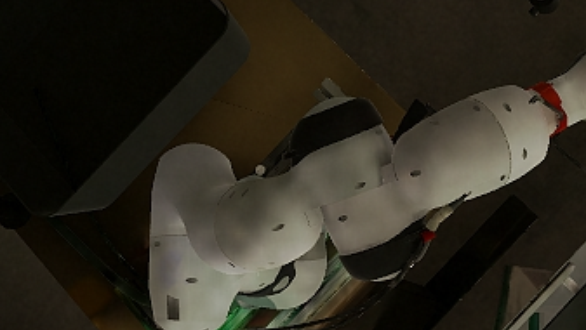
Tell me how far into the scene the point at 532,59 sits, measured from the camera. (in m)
2.80 m
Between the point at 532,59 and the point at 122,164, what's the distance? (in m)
1.02 m
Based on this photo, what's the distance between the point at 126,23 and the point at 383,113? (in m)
0.50 m
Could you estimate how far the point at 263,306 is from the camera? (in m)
2.08 m
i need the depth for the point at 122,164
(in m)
2.18 m
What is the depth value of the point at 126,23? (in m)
2.33 m
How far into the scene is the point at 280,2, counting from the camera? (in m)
2.24 m
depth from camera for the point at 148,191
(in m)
2.27 m
